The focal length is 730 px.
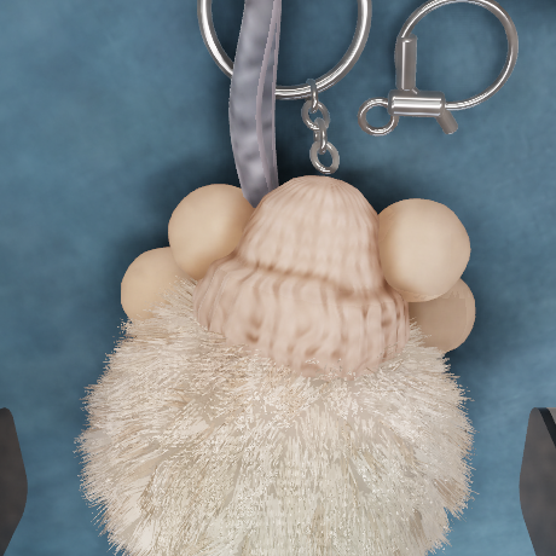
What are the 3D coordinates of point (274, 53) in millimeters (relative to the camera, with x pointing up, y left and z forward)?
(37, 1, 119)

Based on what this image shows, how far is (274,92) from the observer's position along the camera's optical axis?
0.122 metres

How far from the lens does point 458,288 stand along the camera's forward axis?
0.128 metres

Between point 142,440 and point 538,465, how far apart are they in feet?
0.202

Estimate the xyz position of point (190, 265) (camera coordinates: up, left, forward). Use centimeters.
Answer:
(0.2, 1.4, 11.9)

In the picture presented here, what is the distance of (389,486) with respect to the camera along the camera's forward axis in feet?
0.349

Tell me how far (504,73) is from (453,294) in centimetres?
3.9

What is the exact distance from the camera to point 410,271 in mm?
112

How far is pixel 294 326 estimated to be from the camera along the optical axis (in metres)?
0.107

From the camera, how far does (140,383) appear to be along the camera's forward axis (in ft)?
0.368

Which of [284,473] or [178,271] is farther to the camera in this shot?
[178,271]

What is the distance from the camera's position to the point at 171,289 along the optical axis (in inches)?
5.05

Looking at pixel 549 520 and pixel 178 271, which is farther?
pixel 178 271

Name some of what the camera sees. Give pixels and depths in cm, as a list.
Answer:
- plush keychain (259, 406): 10.7 cm

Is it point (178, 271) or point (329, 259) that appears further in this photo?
point (178, 271)

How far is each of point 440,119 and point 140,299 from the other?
0.201ft

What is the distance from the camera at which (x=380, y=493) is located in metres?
0.108

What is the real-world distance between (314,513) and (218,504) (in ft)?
0.046
